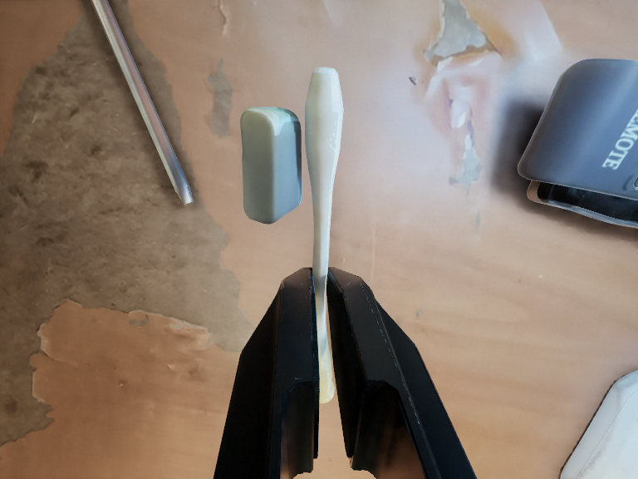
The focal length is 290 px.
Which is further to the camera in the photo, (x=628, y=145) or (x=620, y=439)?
(x=620, y=439)

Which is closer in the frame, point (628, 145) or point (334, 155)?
point (334, 155)

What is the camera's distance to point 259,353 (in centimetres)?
6.0

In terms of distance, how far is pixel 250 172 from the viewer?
0.211 feet

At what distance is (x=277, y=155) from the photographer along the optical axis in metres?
0.061

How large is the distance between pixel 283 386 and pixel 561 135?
0.158 meters

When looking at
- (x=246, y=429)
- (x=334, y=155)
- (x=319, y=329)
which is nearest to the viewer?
(x=246, y=429)

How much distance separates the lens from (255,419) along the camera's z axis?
0.048 metres

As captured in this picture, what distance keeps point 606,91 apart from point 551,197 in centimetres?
5.4

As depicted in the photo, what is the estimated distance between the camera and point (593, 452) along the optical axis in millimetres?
178

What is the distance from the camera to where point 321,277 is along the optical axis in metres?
0.092

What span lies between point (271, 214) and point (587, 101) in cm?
14.7

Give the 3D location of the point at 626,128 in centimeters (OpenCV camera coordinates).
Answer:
(12.9, -4.7, 12.1)

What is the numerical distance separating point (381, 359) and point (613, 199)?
7.30 inches

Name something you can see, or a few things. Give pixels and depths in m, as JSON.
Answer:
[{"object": "thin metal rod", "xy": [141, 99], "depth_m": 0.135}]

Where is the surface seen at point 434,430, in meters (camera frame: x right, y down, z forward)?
(0.019, 0.031, 0.047)

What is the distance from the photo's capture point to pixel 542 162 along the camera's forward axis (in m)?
0.136

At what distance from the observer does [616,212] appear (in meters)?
0.156
